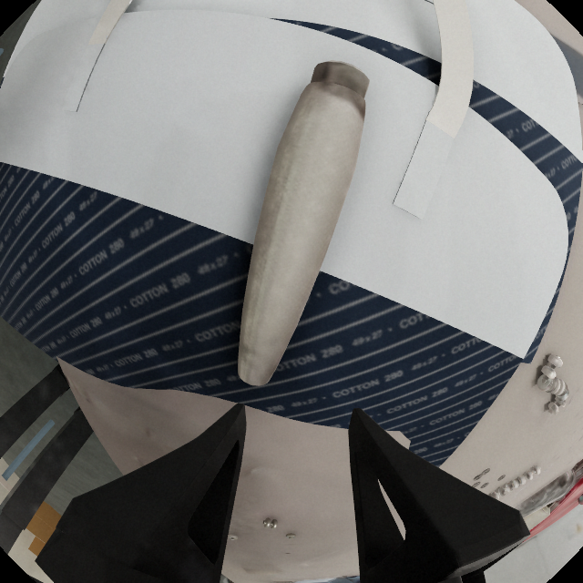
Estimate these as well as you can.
<question>Is the gap between the camera and the point at (113,454) smaller than 0.089 metres?
[A] No
[B] Yes</question>
<answer>A</answer>
<question>Which has the lower depth value, the point at (319,199) or the point at (510,219)?
[A] the point at (510,219)
[B] the point at (319,199)</question>
<answer>B</answer>
<question>Find the distance between the point at (150,342) and the camera.
[A] 0.147 metres
[B] 0.272 metres</question>
<answer>A</answer>
<question>Please report the distance between the lens and the point at (283,230).
[A] 0.029 metres
[B] 0.051 metres
[C] 0.092 metres</question>
<answer>C</answer>
<question>Say how far the point at (283,230) is from the point at (319,199).</question>
<answer>0.017 metres.</answer>
